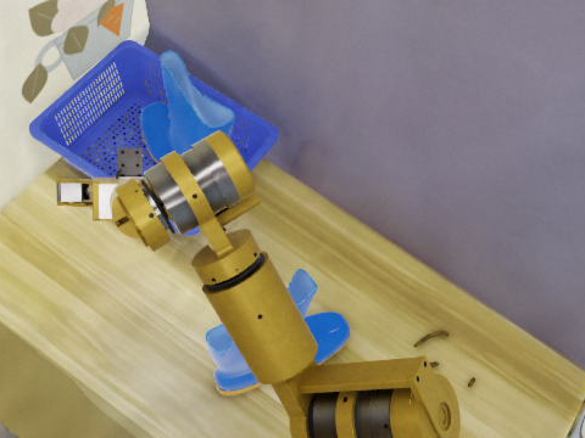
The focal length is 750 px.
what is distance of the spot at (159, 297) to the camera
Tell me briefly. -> 1.25 meters.
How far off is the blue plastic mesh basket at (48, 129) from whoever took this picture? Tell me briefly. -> Depth: 1.29 meters.
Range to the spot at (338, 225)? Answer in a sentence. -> That's 1.36 meters.
